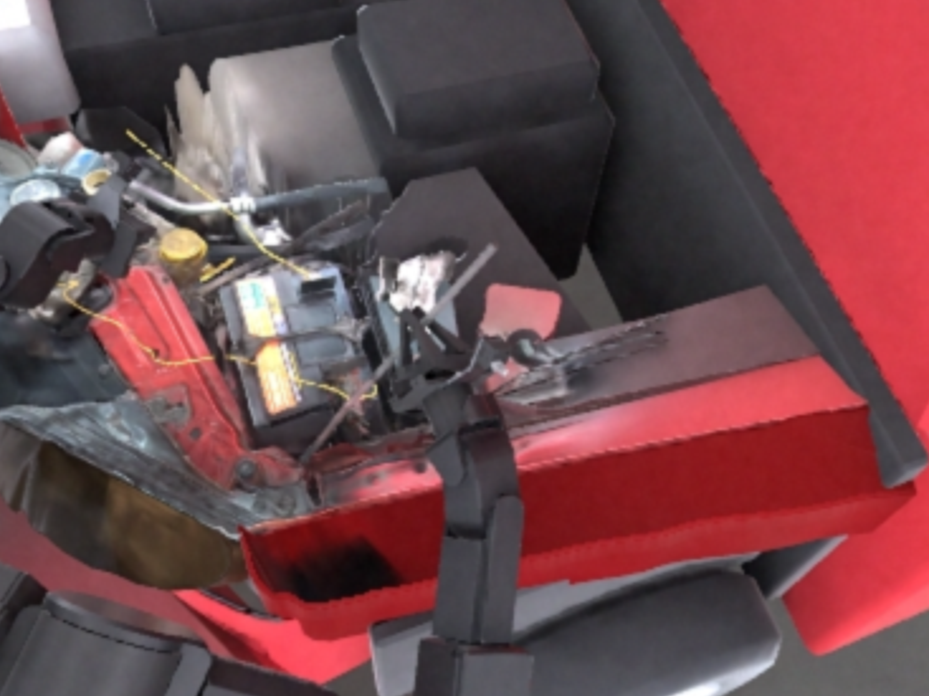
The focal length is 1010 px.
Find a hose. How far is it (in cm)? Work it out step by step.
Position in the image: (272, 206)
Endpoints: (253, 205), (387, 182)
Span in pixels = √((387 − 253)² + (205 − 182)²) = 136 px
Actual span ≈ 21.1 cm
Depth = focal length × actual span ÷ span in pixels = 1010 × 21.1 ÷ 136 = 156.7 cm
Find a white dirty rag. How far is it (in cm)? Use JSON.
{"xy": [416, 287], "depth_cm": 143.2}
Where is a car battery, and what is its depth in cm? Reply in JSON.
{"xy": [269, 398], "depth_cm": 137.3}
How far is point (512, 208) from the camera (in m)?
1.921
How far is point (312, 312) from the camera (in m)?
1.451
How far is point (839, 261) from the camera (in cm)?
136.2
